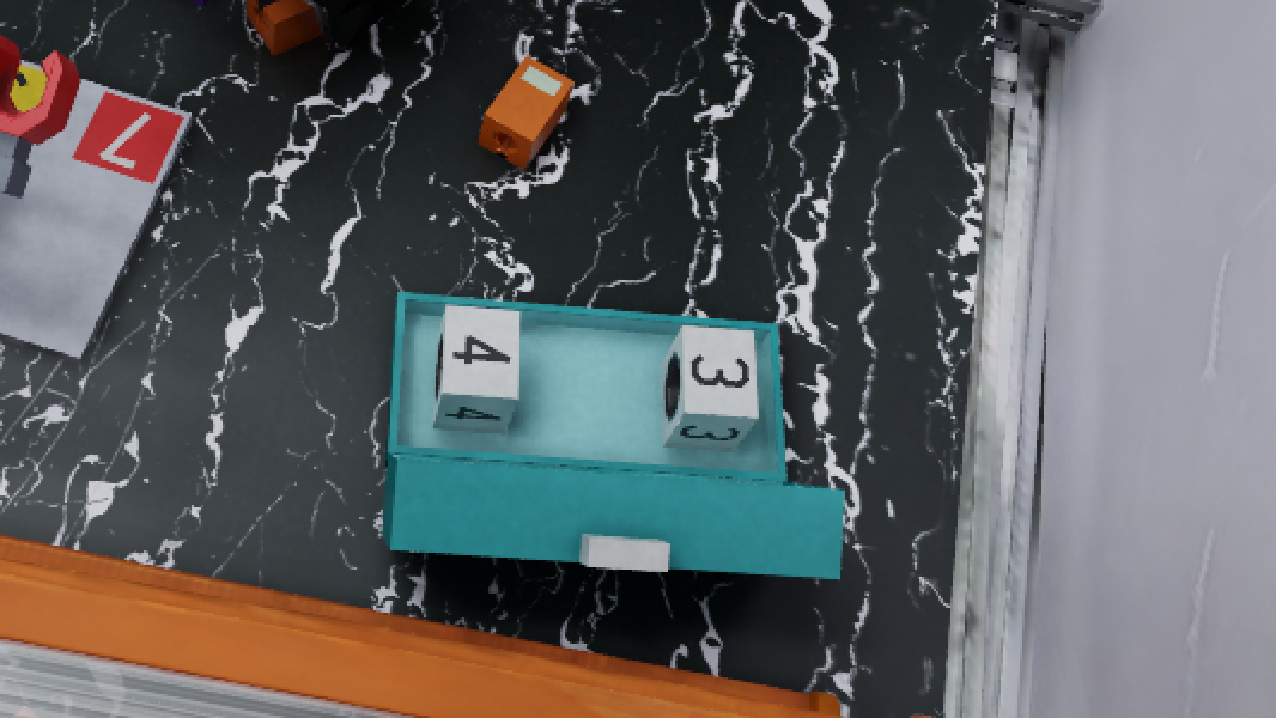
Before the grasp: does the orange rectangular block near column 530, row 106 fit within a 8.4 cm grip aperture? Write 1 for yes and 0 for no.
1
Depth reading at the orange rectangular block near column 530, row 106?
It's 84.0 cm away.
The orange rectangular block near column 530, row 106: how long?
It comes to about 6.5 cm.
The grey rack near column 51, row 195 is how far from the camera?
That's 80.1 cm.
